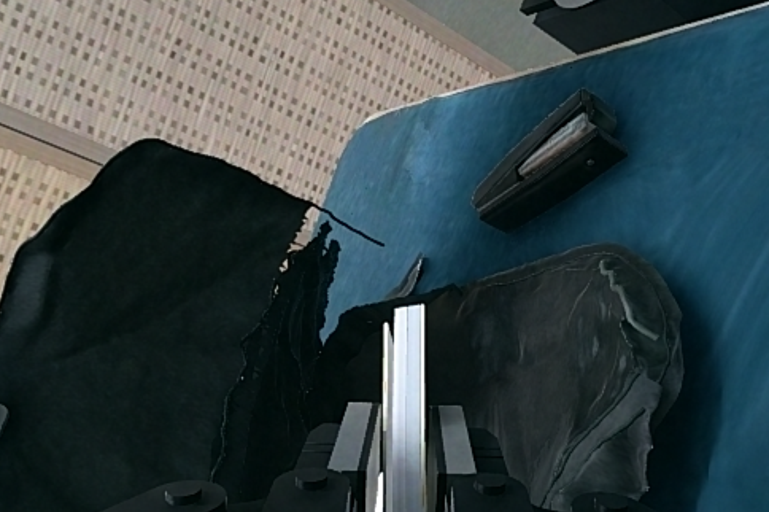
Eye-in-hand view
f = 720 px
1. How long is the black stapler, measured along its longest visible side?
~4.6 inches
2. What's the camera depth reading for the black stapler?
~19.9 inches
